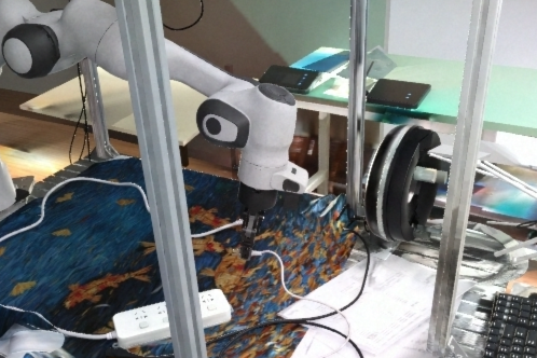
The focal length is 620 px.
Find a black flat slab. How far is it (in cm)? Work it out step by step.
Pixel: (412, 99)
Edges: (370, 90), (425, 97)
Apparent size = sqrt((425 - 370)^2 + (97 - 90)^2) = 55 px
True size ≈ 19.3 cm
Distance = focal length * true size / apparent size = 620 * 19.3 / 55 = 217.6 cm
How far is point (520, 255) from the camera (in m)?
1.28
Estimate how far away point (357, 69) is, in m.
1.32
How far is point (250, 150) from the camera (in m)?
1.11
